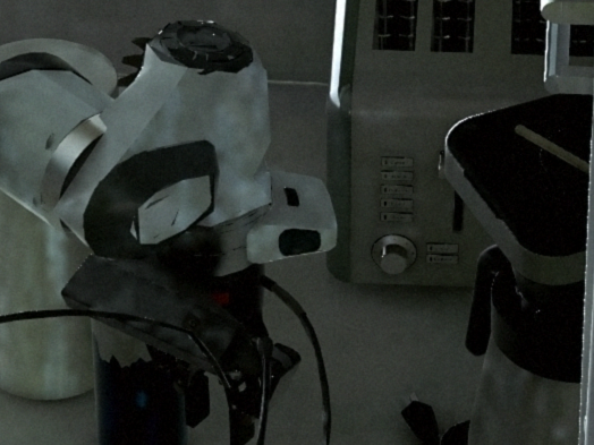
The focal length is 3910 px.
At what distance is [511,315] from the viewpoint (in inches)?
115.84

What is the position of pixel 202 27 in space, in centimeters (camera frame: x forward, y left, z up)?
(271.3, 6.5, 13.5)

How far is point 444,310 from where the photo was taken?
127.59 inches

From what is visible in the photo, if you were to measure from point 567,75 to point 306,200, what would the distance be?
28.6cm

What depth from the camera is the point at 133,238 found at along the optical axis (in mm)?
2666

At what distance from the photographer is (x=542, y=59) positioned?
3.18m

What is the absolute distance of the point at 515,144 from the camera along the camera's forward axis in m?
2.85

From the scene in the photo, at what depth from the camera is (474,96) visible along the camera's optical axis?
3144 mm

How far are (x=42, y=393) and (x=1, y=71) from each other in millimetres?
488

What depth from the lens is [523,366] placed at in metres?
2.90

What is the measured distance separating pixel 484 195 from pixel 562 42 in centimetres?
23.1

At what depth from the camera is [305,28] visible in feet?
11.35

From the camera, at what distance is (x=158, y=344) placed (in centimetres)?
274.3

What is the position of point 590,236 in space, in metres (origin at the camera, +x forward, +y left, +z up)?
(2.483, -0.186, -0.009)

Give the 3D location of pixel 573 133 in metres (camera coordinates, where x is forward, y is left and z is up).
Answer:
(2.860, -0.202, 0.066)

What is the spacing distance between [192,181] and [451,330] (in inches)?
23.36

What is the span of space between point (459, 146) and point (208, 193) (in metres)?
0.24
